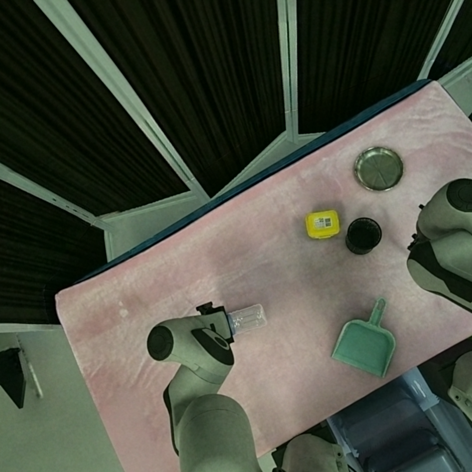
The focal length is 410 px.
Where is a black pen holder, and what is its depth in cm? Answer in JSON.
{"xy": [363, 243], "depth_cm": 118.1}
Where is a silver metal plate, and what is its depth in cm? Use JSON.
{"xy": [377, 169], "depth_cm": 122.0}
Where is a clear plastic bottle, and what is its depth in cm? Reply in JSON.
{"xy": [238, 319], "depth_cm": 113.9}
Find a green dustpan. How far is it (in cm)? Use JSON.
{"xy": [373, 345], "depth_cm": 112.4}
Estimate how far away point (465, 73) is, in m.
1.869
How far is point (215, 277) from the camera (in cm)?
123.7
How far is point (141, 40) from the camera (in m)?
0.940
